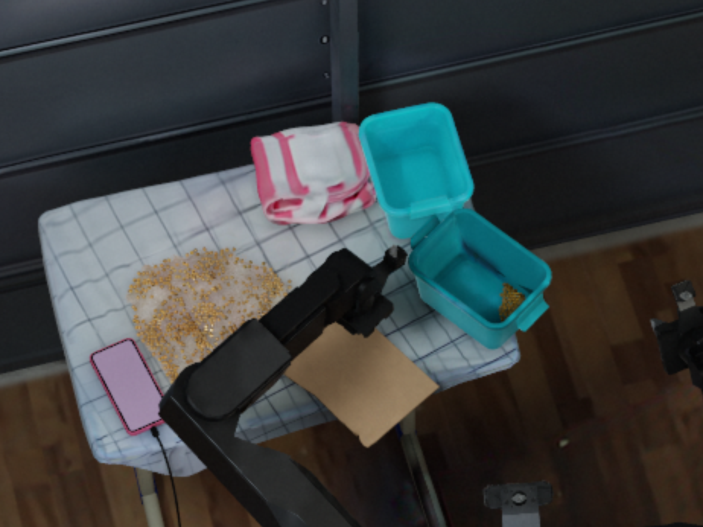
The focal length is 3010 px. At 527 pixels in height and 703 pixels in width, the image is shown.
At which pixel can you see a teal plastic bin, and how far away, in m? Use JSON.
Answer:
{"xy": [448, 267], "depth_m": 4.671}

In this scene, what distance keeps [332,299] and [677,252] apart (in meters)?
1.45

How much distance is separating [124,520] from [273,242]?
818 mm

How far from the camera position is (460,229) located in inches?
182.51

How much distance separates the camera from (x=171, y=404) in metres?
4.13

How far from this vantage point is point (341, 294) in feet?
14.04

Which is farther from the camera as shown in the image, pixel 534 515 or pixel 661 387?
pixel 661 387

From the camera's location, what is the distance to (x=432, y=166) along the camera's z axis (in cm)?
476.7

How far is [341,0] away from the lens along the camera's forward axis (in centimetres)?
455.1

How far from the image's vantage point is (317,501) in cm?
413.0

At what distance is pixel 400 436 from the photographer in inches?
209.74

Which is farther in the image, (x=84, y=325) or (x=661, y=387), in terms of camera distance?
(x=661, y=387)

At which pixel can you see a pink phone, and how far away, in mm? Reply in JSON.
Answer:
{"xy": [130, 367], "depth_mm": 4574}

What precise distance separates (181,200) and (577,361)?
1.02 meters

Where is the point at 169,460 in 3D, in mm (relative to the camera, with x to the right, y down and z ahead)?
(-275, 298, 4557)

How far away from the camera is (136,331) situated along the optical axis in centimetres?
462.0

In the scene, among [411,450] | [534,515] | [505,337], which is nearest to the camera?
[534,515]

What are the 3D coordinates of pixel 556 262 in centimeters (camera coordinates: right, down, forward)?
(37.8, -0.1, 556.4)

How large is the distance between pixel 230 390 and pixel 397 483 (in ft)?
4.08
